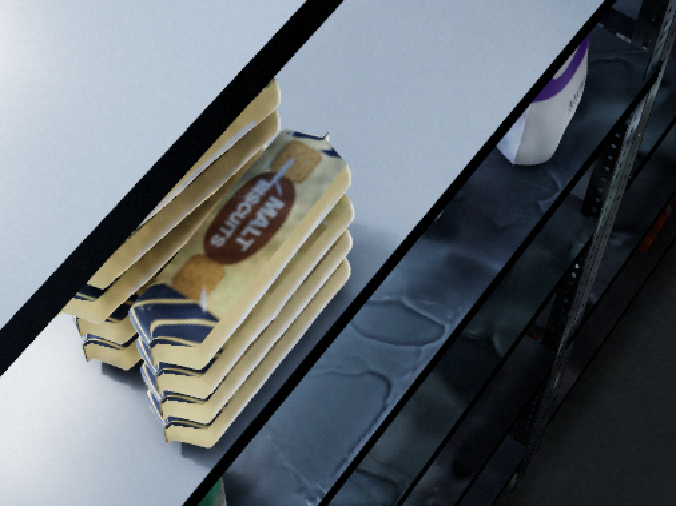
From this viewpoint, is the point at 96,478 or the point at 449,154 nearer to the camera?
the point at 96,478

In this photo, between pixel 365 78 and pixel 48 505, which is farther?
pixel 365 78

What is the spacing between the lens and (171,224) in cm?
107.4

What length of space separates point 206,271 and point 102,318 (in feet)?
0.33

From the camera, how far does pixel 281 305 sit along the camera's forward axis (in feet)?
3.58

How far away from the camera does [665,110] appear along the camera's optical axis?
7.333ft

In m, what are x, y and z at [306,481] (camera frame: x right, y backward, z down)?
(-0.031, -1.536, 0.224)

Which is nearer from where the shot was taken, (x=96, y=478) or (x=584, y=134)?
(x=96, y=478)

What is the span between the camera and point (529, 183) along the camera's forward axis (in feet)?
5.66

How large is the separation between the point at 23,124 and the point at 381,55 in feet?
1.93

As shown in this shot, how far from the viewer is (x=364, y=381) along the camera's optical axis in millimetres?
1594

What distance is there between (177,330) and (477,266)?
0.71 meters

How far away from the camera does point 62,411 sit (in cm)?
115.6

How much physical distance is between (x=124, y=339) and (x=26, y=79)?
1.149 ft

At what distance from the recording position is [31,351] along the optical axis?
1.18 m

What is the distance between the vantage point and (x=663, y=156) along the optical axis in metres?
2.66

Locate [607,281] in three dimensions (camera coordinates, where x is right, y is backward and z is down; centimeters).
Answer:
(43.6, -252.8, 4.5)

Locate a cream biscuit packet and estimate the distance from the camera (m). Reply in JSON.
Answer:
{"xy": [209, 289], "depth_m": 1.022}
